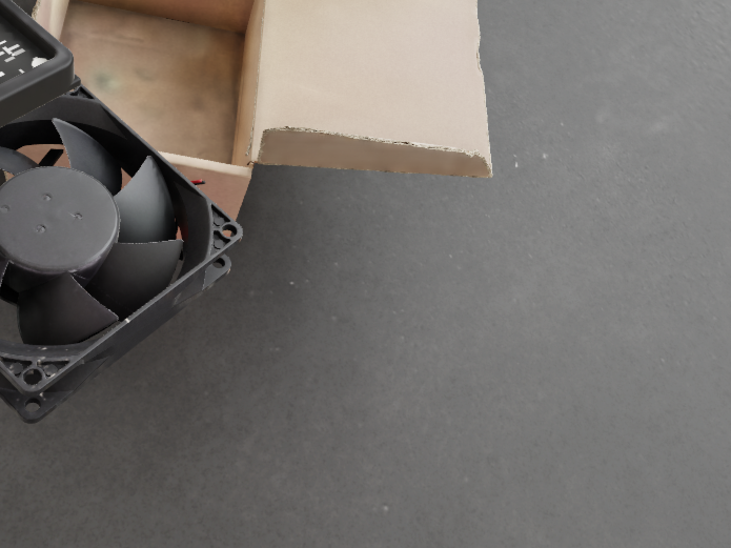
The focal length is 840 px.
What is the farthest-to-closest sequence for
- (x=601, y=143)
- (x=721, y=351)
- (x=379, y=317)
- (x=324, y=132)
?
(x=601, y=143), (x=721, y=351), (x=379, y=317), (x=324, y=132)

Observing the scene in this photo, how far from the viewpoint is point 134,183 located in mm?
286

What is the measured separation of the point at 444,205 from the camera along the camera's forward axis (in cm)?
55.4

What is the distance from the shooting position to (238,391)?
45.7 centimetres

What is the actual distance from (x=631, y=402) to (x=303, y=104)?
273 mm

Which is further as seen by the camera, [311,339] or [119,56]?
[119,56]

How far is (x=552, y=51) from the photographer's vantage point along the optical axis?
0.650 metres

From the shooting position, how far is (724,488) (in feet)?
1.719

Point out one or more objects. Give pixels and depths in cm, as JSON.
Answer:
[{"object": "cooling fan", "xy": [106, 262], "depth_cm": 27.2}]

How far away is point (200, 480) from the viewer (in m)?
0.431

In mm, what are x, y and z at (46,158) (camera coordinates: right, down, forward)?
(-119, -43, 303)

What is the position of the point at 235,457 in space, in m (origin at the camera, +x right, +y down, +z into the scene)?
(-0.069, 0.096, 0.441)

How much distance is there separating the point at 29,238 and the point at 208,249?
0.058m

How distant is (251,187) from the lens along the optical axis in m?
0.516

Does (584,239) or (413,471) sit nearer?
(413,471)

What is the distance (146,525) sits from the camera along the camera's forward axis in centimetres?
41.4

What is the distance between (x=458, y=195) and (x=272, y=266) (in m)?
0.142

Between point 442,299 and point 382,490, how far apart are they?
0.411ft
